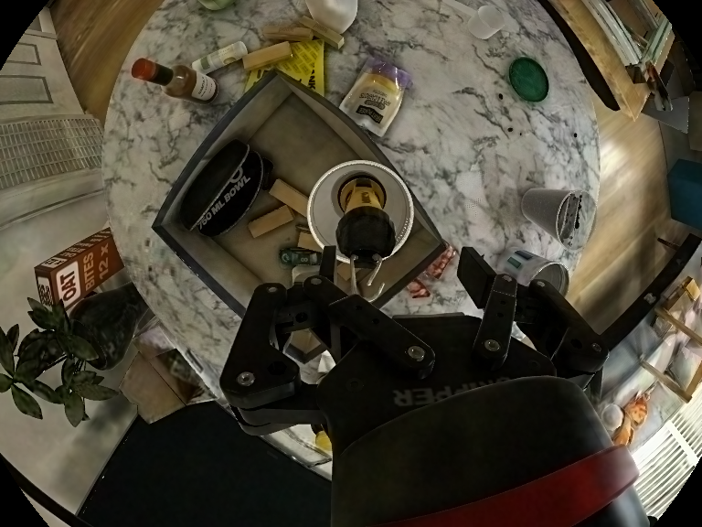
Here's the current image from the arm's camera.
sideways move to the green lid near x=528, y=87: right: 11.1 inches
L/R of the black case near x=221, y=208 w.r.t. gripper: left
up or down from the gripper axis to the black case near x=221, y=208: down
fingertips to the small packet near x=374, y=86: 11.5 inches
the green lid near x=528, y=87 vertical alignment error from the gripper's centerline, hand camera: up: 7.3 inches
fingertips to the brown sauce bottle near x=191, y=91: 14.2 inches
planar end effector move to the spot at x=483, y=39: right: 7.7 inches, up: 10.1 inches
